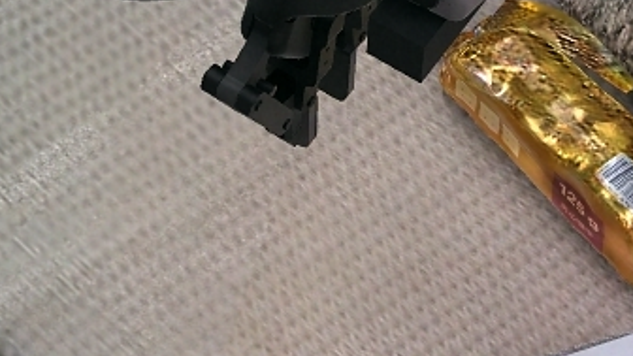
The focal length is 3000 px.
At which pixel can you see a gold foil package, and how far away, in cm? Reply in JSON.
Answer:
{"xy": [592, 140], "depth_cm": 157.0}

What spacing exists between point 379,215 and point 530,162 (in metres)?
0.085

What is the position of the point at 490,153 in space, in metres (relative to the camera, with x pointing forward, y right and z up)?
(1.621, 0.094, 0.013)

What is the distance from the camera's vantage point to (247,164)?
63.55 inches

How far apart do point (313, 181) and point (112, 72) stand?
0.130 meters

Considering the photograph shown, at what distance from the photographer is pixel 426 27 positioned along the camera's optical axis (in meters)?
1.130

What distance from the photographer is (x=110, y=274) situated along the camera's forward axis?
5.175ft

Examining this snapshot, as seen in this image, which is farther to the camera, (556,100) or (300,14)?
(556,100)

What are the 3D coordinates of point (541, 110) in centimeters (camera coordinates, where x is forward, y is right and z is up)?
(157.9, 11.8, 3.6)

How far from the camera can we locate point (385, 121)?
163.0 cm

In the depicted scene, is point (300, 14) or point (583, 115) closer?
point (300, 14)

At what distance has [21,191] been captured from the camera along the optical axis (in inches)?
63.05

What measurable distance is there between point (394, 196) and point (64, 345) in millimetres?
196

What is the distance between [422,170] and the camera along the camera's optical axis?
161.5cm

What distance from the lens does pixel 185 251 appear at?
5.203 feet

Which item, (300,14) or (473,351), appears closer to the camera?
(300,14)

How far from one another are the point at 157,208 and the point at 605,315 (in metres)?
0.244

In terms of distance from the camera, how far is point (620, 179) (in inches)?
61.32
